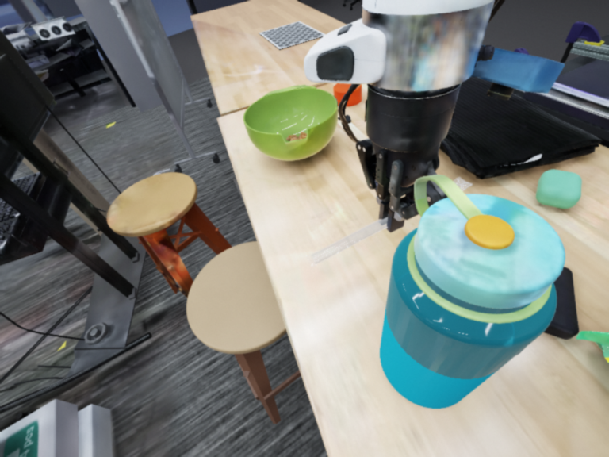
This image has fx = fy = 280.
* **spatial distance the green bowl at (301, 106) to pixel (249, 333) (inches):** 21.5
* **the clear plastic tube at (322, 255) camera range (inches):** 13.3
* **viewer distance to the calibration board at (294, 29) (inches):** 48.2
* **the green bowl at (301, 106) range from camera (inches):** 24.9
